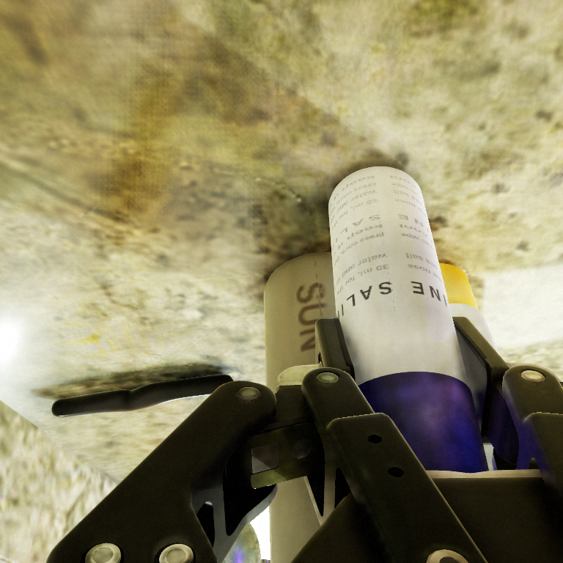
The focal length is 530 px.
Operator: Break down the path from the hand to the black razor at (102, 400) into its three gripper-frame parts.
Robot: 0.136 m left, then 0.089 m down, then 0.111 m forward.
